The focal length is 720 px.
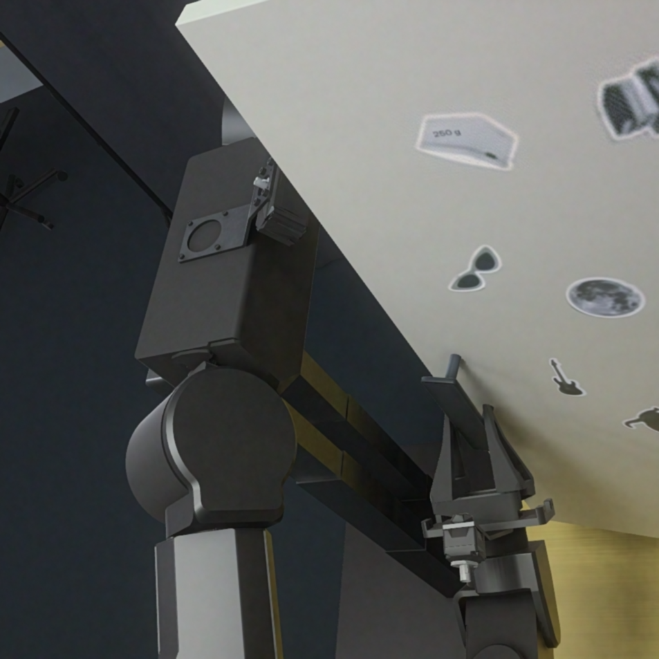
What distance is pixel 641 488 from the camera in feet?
2.40

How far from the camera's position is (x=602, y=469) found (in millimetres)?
717

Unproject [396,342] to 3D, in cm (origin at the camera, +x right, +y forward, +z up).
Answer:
(21.4, 231.4, -4.0)

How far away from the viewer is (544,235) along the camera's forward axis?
0.42 m

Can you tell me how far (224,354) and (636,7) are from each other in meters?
0.44

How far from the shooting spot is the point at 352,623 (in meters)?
1.65

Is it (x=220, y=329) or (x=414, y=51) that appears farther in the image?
(x=220, y=329)

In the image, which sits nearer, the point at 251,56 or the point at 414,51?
the point at 414,51

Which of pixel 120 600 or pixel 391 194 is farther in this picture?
pixel 120 600

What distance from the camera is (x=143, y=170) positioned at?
7.641ft

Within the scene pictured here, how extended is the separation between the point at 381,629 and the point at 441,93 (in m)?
1.48

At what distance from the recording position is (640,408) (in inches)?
22.82

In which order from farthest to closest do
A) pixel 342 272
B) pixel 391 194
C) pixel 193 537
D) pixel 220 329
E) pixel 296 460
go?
pixel 342 272
pixel 296 460
pixel 220 329
pixel 193 537
pixel 391 194

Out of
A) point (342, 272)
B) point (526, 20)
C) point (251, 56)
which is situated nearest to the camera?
point (526, 20)

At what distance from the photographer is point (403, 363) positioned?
2.26 m

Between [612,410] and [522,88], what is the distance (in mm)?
350

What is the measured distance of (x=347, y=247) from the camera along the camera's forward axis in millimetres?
497

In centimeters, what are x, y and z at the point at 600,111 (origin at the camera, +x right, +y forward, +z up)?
(12.5, 33.2, 10.1)

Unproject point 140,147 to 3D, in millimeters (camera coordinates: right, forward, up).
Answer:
(-590, 2252, 570)

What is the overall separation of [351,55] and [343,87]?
22 mm

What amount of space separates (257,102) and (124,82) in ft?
6.00

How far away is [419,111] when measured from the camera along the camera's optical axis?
366 millimetres

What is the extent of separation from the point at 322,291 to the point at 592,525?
177.2 centimetres
